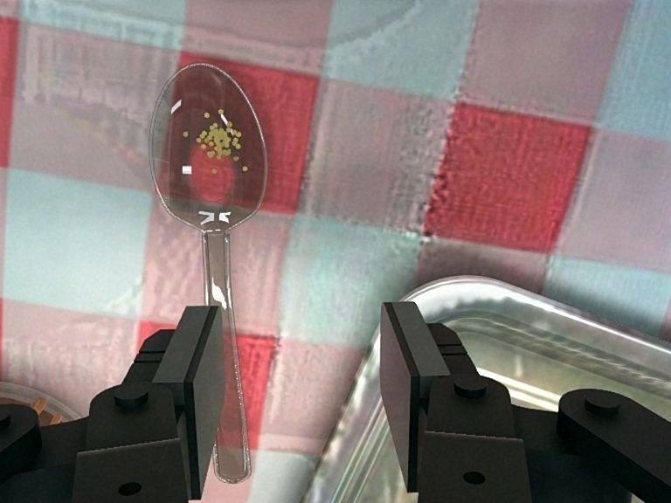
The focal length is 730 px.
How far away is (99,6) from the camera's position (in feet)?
0.645

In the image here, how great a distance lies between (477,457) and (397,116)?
13.9 cm

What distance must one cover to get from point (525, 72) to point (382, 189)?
0.172 feet

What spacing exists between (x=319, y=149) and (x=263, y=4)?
0.042 m

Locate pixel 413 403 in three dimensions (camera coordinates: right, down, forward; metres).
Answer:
(0.013, 0.025, 0.120)

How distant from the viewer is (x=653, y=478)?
0.298ft

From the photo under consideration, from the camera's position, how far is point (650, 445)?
0.318 feet

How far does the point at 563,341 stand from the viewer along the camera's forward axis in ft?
0.705

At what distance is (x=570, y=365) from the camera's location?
23.6 cm

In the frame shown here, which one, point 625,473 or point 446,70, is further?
point 446,70

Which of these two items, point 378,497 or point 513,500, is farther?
point 378,497

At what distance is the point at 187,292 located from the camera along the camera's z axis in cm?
22.3

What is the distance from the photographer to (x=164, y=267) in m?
0.220

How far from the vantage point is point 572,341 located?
215 millimetres

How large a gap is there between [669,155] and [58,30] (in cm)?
17.8

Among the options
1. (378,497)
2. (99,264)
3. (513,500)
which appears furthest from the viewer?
(378,497)

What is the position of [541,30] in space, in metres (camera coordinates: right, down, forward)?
(0.058, -0.062, 0.205)
